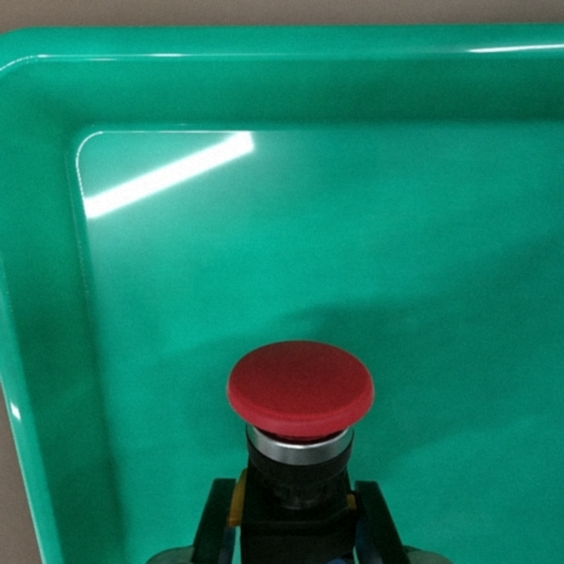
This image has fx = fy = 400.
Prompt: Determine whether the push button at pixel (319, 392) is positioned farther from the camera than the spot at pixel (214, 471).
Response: no

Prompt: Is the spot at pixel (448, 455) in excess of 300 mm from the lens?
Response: no

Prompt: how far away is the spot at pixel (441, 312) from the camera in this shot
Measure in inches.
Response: The spot at pixel (441, 312) sits about 6 in away.

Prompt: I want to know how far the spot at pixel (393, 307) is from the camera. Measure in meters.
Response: The spot at pixel (393, 307) sits about 0.15 m away.

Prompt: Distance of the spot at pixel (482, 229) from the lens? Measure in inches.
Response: Somewhere near 5 in.

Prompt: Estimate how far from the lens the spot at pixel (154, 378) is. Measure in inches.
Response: Looks like 6 in.

